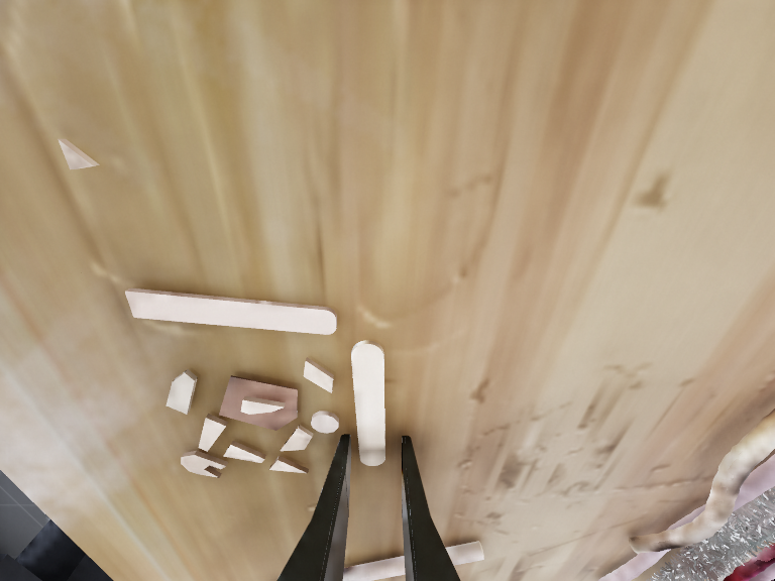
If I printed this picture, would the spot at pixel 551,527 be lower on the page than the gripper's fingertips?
yes

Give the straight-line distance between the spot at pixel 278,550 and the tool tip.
96 mm

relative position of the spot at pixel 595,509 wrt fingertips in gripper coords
102 mm right, 44 mm down, 6 mm forward

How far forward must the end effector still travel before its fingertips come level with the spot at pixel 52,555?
47 mm

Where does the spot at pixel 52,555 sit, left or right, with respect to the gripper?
left

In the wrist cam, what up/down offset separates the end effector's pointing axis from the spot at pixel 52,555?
186 mm down

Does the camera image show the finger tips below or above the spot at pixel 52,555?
above

